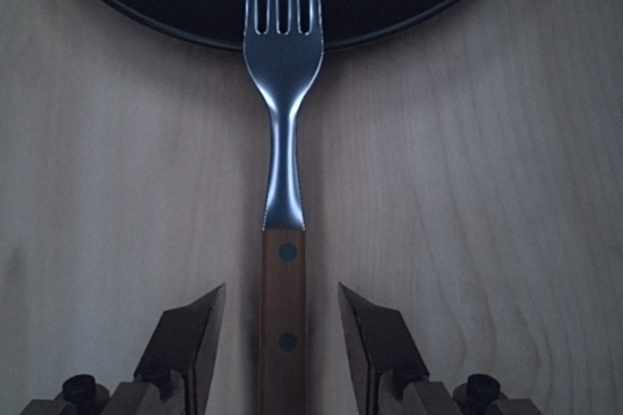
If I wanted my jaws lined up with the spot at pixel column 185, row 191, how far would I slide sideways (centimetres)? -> 3.6 centimetres left
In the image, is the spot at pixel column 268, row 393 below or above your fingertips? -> below
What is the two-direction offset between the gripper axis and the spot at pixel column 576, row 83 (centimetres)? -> 11.5 centimetres right, then 6.2 centimetres up
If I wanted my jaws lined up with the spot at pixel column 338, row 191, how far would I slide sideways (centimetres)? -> 2.1 centimetres right
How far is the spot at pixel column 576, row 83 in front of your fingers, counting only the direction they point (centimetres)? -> ~5.4 centimetres
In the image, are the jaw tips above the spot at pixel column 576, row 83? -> no
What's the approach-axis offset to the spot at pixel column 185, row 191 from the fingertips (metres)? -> ~0.034 metres
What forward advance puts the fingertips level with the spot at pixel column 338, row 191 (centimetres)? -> ~3.4 centimetres
